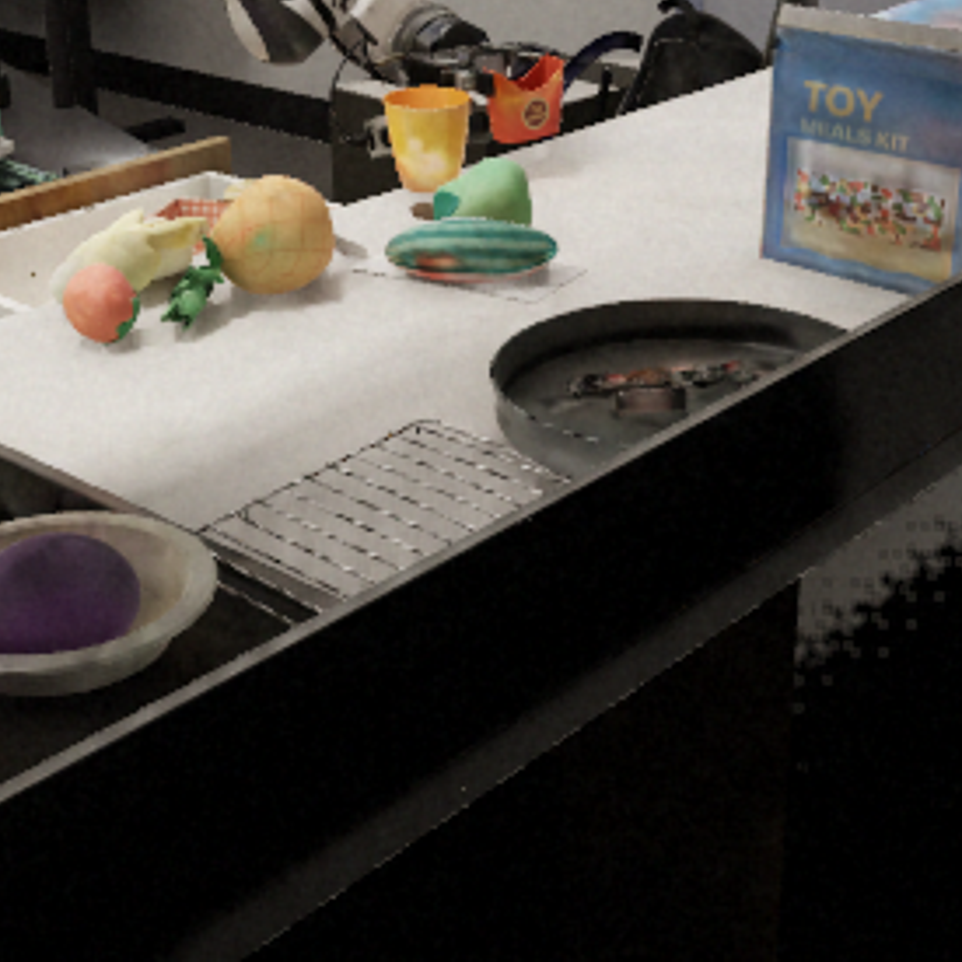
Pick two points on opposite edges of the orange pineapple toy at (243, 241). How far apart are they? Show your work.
Real span: about 7.2 cm
Edges: (228, 206), (267, 293)
Apparent span = sqrt((267 - 228)^2 + (293 - 206)^2) = 95 px
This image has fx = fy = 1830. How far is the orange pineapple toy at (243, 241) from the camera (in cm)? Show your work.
Distance from the camera = focal length * real span / apparent span = 1830 * 7.2 / 95 = 138.7 cm
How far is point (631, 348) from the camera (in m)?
1.281
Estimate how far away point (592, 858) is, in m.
1.255
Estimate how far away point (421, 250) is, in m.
1.409
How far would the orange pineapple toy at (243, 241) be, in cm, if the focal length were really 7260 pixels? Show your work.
Distance from the camera = focal length * real span / apparent span = 7260 * 7.2 / 95 = 550.2 cm
